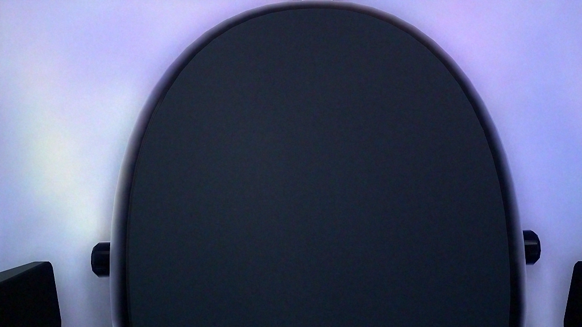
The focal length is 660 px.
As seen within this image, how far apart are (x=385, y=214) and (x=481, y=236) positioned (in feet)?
0.052

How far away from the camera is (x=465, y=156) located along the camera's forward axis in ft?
0.354

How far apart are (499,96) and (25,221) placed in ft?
0.325

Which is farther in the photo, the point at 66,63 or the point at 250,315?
the point at 66,63

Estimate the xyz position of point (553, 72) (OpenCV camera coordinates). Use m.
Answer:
(0.054, -0.019, 0.136)

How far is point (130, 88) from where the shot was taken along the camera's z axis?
0.136m

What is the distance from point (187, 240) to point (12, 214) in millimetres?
46

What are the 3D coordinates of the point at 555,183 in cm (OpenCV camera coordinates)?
(5.3, 0.4, 13.1)

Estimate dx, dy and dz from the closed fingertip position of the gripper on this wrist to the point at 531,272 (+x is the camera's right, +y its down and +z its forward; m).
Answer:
(0.043, -0.001, 0.013)

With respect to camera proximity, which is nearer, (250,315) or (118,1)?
(250,315)

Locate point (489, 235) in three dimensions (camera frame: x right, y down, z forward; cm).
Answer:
(3.2, 1.2, 10.5)

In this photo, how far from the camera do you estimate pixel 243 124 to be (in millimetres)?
109

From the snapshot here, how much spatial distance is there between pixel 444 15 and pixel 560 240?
0.052 meters

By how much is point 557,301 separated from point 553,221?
1.6 cm

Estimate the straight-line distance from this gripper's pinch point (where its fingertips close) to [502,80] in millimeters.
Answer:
60

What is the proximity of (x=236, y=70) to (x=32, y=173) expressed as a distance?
5.1cm

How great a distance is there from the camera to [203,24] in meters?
0.139

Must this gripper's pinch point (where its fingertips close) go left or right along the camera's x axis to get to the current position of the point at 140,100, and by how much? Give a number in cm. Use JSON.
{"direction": "left", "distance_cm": 3.5}

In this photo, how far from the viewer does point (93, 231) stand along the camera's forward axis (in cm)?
13.0

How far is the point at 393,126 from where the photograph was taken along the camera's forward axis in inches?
4.29

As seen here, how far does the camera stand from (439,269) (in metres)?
0.104

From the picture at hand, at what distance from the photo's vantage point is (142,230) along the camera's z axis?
106 mm

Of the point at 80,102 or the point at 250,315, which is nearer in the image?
the point at 250,315

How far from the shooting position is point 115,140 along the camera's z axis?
0.439 feet
